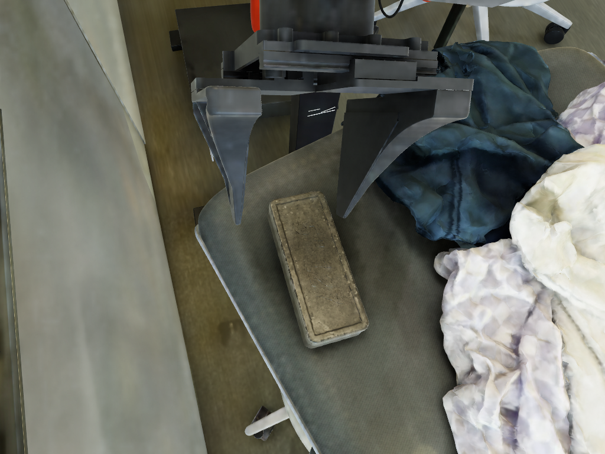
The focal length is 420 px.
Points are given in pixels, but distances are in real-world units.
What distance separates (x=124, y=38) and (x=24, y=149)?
1.118 metres

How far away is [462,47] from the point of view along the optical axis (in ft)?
1.538

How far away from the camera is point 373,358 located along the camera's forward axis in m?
0.347

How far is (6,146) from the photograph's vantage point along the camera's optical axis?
1.333 ft

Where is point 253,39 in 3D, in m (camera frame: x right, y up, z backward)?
(-0.021, 0.082, -0.183)

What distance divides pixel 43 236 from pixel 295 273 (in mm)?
282

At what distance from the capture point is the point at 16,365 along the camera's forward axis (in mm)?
198

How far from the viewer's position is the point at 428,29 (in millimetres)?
1469

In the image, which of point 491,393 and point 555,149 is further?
point 555,149

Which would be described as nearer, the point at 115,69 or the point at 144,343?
the point at 144,343

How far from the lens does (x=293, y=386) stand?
1.105 ft

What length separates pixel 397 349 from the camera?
353 millimetres

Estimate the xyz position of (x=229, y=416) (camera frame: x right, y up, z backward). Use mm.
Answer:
(-175, -455, -1009)

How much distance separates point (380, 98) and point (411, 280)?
7.68 inches

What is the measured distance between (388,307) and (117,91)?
0.942 meters

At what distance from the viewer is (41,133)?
0.500 meters

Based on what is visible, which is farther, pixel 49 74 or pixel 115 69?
pixel 115 69

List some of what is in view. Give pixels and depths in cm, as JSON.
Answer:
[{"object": "patterned cloth", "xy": [488, 305], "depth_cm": 33.9}, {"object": "eraser", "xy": [328, 305], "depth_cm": 33.1}]
